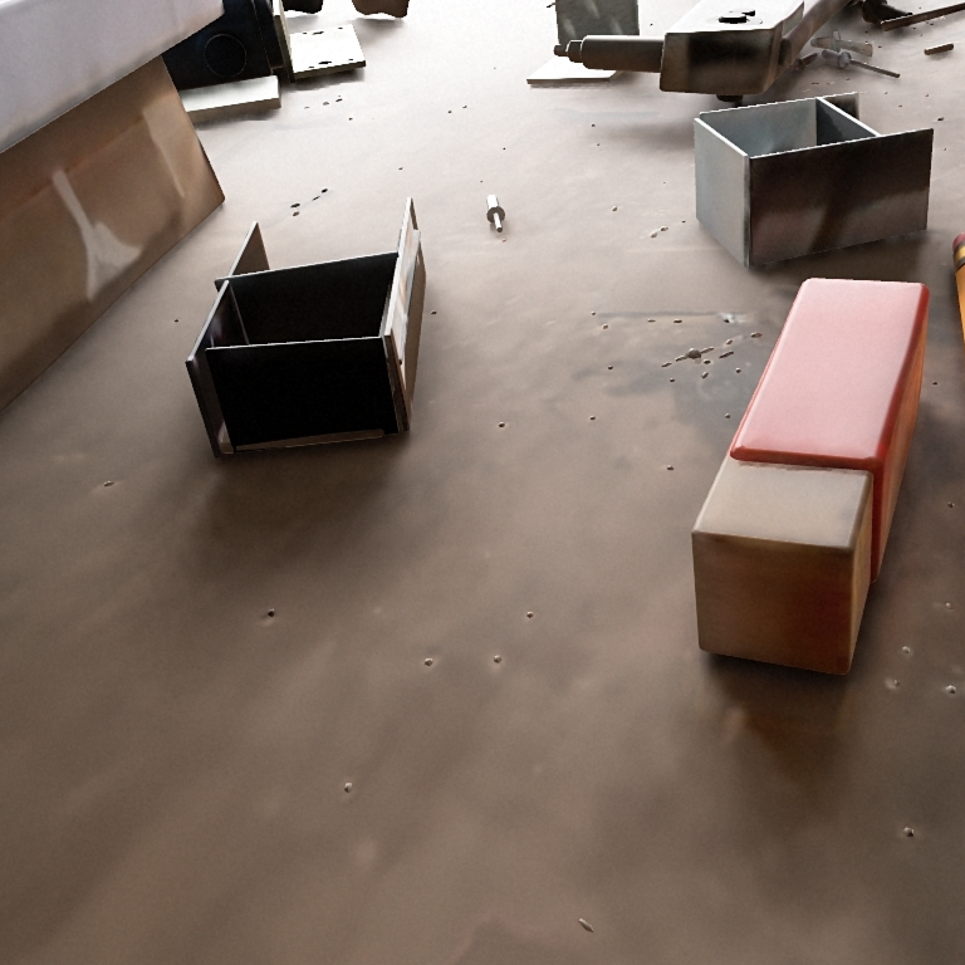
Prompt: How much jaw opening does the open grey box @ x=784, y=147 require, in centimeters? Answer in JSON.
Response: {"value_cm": 6.7}

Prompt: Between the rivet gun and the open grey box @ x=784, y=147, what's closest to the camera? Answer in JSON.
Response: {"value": "open grey box"}

